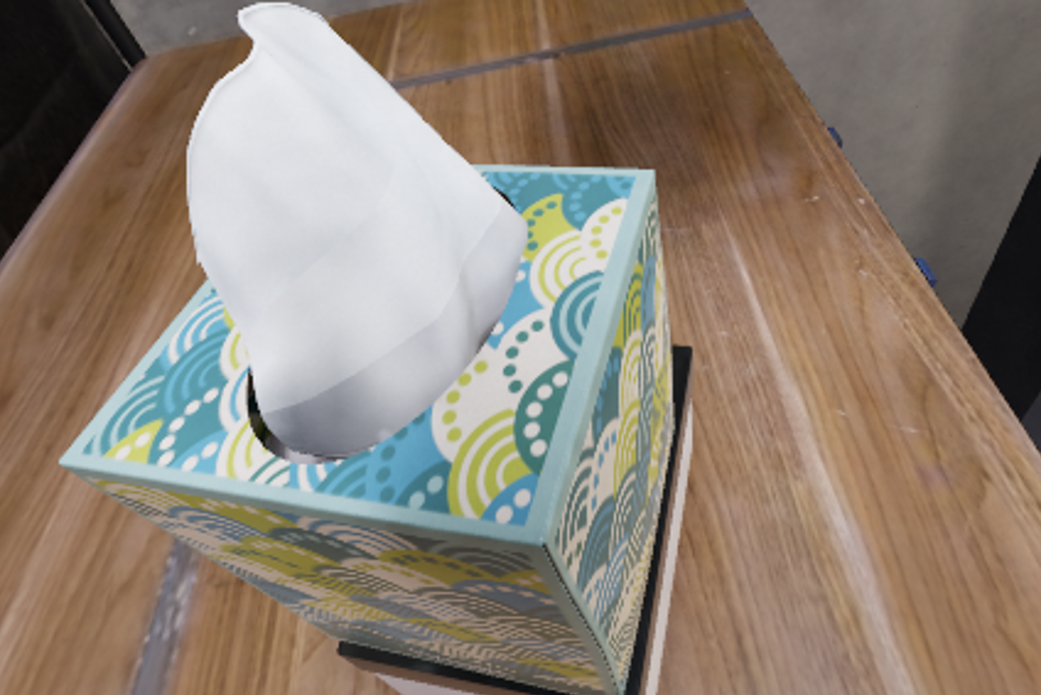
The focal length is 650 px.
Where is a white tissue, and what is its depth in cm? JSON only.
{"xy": [340, 313], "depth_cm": 12.8}
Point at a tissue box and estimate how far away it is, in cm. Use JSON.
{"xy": [558, 519], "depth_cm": 11.9}
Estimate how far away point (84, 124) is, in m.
0.73
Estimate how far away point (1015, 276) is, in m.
0.68
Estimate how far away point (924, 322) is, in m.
0.40
